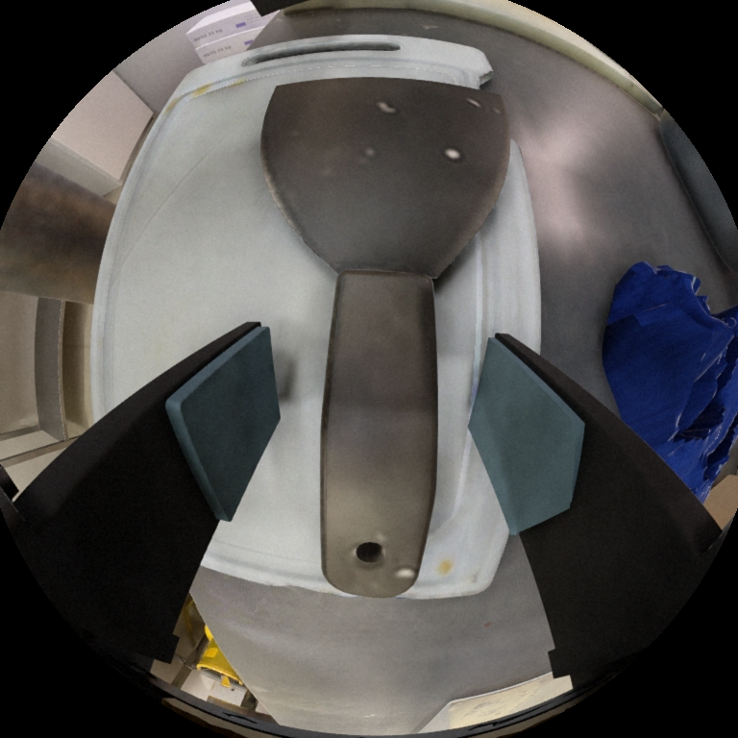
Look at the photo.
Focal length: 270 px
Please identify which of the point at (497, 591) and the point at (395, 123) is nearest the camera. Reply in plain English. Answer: The point at (395, 123) is in front.
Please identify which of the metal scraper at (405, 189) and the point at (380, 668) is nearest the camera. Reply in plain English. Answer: The metal scraper at (405, 189) is in front.
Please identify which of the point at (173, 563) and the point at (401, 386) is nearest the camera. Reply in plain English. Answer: The point at (173, 563) is in front.
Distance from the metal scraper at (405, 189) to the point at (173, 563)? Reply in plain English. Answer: That's roughly 0.104 metres.
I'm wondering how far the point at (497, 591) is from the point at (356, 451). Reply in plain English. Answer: That's roughly 0.121 metres.
